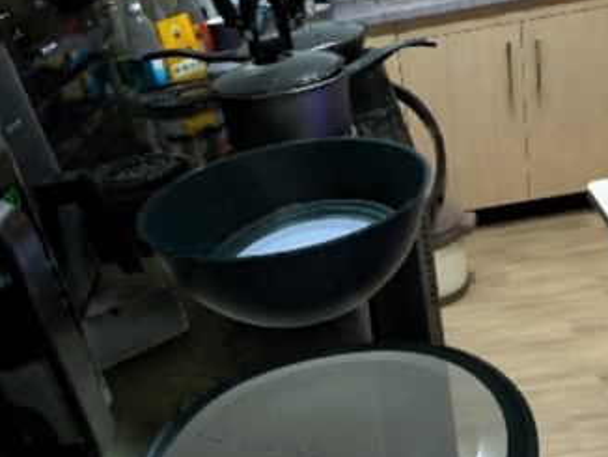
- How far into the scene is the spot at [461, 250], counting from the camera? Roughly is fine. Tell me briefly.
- Depth: 227 centimeters.
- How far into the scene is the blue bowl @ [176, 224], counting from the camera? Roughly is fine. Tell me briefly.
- Depth: 80 centimeters.
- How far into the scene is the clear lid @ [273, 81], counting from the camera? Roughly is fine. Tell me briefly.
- Depth: 94 centimeters.
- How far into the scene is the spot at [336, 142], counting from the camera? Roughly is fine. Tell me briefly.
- Depth: 85 centimeters.
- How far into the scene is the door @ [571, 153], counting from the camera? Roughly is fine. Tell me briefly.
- Depth: 253 centimeters.
